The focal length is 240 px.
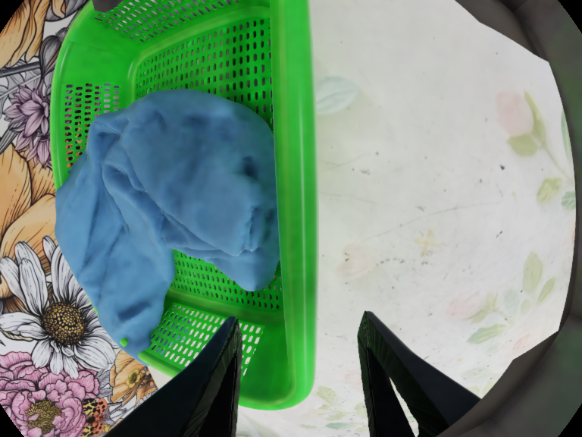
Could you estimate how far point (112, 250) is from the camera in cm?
21.4

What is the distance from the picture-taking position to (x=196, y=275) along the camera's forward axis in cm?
25.3

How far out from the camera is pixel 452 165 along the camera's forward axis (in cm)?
15.4

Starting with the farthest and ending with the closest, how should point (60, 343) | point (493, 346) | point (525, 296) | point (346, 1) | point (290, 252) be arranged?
point (60, 343) → point (493, 346) → point (525, 296) → point (346, 1) → point (290, 252)

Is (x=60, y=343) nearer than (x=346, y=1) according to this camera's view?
No

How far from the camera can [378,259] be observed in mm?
194

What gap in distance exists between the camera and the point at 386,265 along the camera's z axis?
0.634 feet

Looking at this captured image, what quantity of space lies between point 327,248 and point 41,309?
435 mm

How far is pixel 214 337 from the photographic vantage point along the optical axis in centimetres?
7.6

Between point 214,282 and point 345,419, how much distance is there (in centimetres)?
31.1

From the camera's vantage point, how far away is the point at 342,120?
0.169 m

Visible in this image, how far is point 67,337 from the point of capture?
24.8 centimetres

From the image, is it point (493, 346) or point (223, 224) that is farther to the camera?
point (493, 346)

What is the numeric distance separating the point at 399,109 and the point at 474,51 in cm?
9.2

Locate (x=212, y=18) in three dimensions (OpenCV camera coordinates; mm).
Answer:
(-73, -187, 159)

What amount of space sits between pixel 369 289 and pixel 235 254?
126 mm

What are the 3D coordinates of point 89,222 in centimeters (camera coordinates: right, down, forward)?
(-20.4, 0.4, 18.0)
